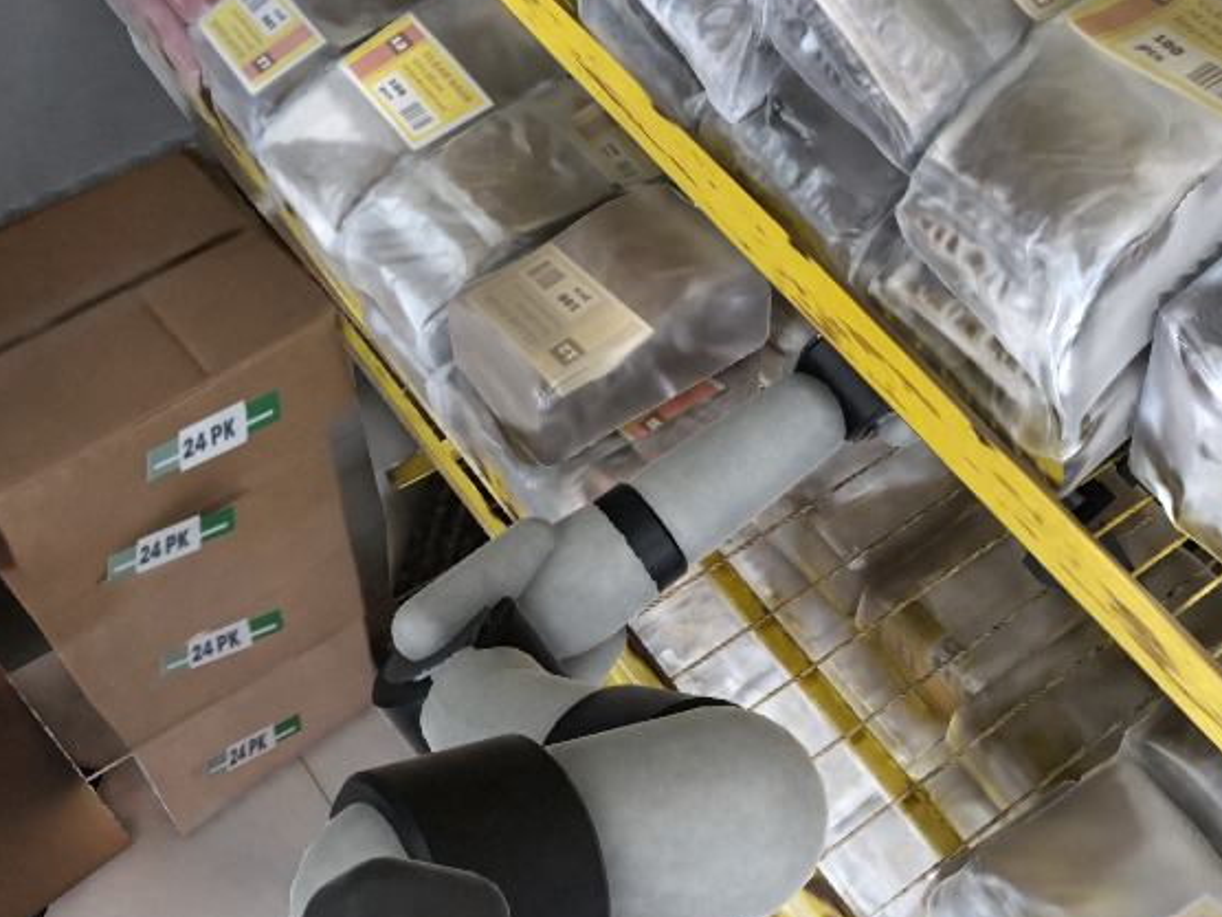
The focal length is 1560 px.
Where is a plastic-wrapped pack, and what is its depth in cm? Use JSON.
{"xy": [640, 326], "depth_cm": 92.2}
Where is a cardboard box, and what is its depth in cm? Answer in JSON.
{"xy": [190, 570], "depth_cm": 152.4}
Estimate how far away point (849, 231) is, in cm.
75.5
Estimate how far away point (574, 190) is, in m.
1.004
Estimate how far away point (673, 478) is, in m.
0.854
